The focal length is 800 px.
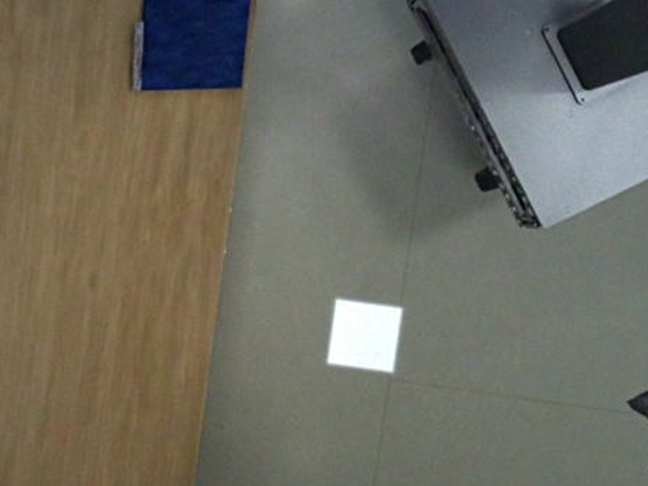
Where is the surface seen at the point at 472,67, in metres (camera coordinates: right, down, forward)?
(0.294, -0.361, 1.733)

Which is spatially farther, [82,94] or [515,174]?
[515,174]

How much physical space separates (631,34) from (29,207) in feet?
3.474

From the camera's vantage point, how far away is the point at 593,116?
5.791 feet

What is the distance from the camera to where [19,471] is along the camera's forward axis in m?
1.231

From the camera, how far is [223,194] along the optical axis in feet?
4.109

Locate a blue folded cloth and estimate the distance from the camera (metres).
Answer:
[168, 44], 1.224 metres

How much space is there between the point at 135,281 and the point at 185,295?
3.25 inches

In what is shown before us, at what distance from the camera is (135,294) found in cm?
124.2

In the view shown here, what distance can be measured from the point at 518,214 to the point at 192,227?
0.876m

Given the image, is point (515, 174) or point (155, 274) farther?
point (515, 174)

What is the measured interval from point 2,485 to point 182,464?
299mm

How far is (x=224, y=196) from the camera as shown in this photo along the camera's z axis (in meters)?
1.253

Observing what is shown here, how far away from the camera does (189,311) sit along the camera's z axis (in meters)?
1.253

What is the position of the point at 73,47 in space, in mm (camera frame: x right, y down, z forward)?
(-395, -311, 1215)

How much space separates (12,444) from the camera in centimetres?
122.8

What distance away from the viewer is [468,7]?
5.664ft
